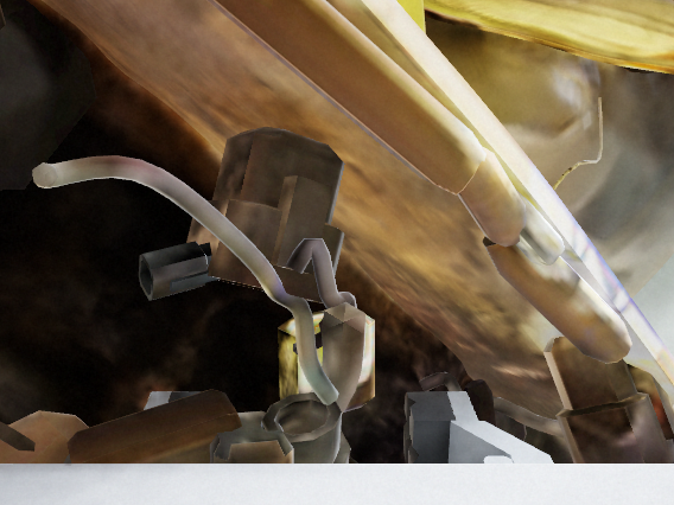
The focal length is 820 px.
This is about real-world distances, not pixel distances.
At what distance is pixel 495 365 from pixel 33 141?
160 millimetres

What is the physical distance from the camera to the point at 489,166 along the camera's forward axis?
0.490 ft

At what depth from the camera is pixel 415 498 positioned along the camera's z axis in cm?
13.8

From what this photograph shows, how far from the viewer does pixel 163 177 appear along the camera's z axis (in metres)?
0.141

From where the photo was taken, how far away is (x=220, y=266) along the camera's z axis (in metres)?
0.166

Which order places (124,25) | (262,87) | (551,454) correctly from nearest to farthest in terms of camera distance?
(262,87) → (124,25) → (551,454)

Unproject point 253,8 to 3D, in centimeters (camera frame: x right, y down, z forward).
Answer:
(-1.3, -3.8, 12.7)

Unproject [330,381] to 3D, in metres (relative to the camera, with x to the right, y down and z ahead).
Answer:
(-0.001, 0.027, 0.175)

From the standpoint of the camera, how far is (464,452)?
17.9 cm

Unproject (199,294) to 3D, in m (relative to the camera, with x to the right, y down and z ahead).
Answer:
(-0.044, 0.014, 0.264)

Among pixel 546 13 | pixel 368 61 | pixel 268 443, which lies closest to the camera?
pixel 368 61

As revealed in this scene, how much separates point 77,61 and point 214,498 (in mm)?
123

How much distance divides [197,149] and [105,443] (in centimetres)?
12.2

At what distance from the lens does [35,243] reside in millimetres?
259

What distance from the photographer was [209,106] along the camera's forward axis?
0.753 feet

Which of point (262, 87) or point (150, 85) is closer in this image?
point (262, 87)

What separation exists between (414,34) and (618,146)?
0.218m

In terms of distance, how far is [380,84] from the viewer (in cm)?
13.8

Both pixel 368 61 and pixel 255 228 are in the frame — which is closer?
pixel 368 61

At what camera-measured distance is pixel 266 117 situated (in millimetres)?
207

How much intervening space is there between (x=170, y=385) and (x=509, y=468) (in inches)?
5.34

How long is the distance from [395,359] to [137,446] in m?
0.139

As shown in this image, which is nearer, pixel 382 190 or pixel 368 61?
pixel 368 61
